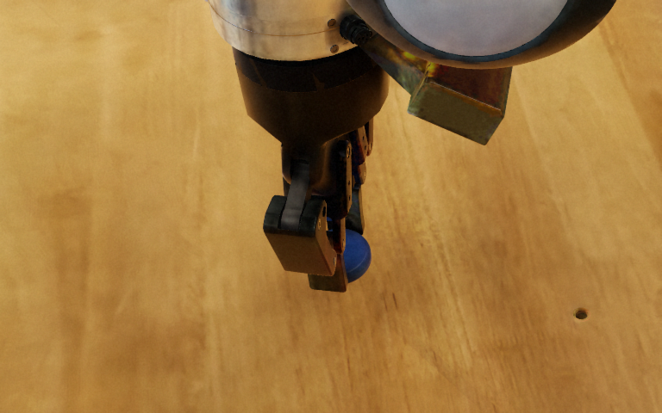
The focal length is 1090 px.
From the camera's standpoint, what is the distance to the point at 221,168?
0.759m

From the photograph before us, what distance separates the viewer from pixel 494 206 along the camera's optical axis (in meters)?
0.717

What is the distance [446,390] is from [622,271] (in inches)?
5.52

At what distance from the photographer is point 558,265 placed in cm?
67.9

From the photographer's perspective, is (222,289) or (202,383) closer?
(202,383)

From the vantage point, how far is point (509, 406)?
0.611 meters

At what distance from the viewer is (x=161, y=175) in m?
0.758

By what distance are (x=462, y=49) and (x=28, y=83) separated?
1.819ft

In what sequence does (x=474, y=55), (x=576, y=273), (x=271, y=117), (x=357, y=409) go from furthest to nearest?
(x=576, y=273)
(x=357, y=409)
(x=271, y=117)
(x=474, y=55)

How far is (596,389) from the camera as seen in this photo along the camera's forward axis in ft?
2.019

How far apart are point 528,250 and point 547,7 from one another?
362mm

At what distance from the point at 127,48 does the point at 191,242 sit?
0.719ft

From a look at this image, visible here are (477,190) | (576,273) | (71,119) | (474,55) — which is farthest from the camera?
(71,119)

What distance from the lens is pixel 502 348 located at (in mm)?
639

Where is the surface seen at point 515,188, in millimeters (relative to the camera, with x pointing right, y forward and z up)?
(123, 727, 12)

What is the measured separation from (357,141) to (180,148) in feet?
0.745

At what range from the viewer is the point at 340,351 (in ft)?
2.117

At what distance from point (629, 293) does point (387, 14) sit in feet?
1.196

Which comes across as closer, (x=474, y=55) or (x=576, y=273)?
(x=474, y=55)

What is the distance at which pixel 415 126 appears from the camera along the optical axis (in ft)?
2.541

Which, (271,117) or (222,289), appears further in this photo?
(222,289)

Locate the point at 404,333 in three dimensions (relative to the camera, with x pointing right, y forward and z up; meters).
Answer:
(0.044, 0.651, -0.076)

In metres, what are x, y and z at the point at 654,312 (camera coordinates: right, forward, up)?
(0.193, 0.649, -0.063)
